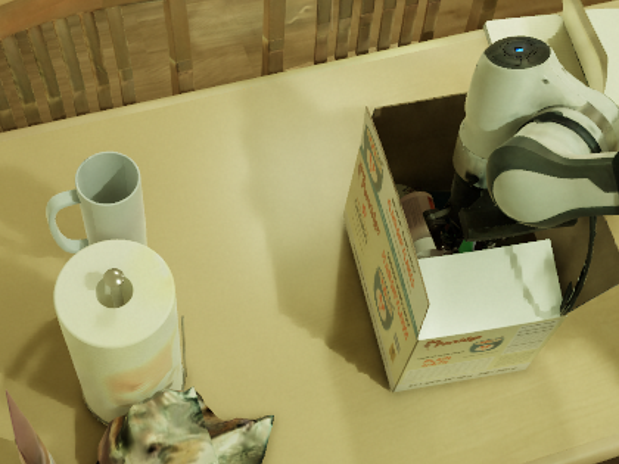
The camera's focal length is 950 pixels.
### How much distance separates the camera from the tall white mug at x=115, y=193?
A: 1.81 m
B: 1.29 m
B: 1.29 m

### How much distance separates the camera from the crumpled bag at x=199, y=457?
A: 2.02 m
B: 1.14 m
B: 1.14 m

### How much distance separates the camera from the spot at x=127, y=120?
A: 1.53 m
B: 0.99 m
C: 0.65 m
D: 2.35 m
A: 1.53 m

### How much distance separates the camera from the spot at x=554, y=354?
A: 0.77 m
B: 4.52 m
C: 2.51 m
D: 1.39 m
D: 1.39 m

### How much distance separates the camera from the spot at x=276, y=345?
A: 0.82 m
B: 2.25 m
C: 0.49 m
D: 1.36 m
D: 1.36 m

### How much distance separates the camera from the spot at x=579, y=258?
A: 1.21 m
B: 1.81 m
A: 1.21 m

### how far away is the spot at x=388, y=156 from the camera in this shot
A: 0.62 m
B: 1.35 m
C: 0.28 m
D: 0.13 m
B: 1.35 m

